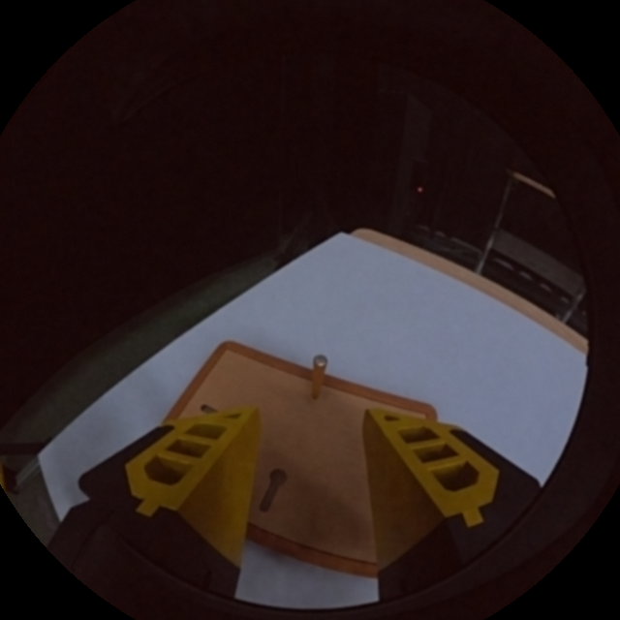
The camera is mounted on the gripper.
> Which is closer: point (511,374), point (468,273)?
That's point (511,374).
> From where this photo was taken, how far away is point (567,289)?
93.8 centimeters from the camera.
> camera to point (134,273) distance pls
I'd estimate 77.8 centimeters.
> camera to point (131,219) longer than camera to point (384,317)? Write 1 for yes and 0 for no.
1
> What's the distance between point (567,289) and point (511,374)?
I'd say 163.5 centimeters.
> I need the actual distance from point (131,219) to point (134,273), not the on-screen one.
I get 21.9 centimeters.
> Compute the depth of point (476,367) in camera coordinates.
It's about 19.5 centimeters away.
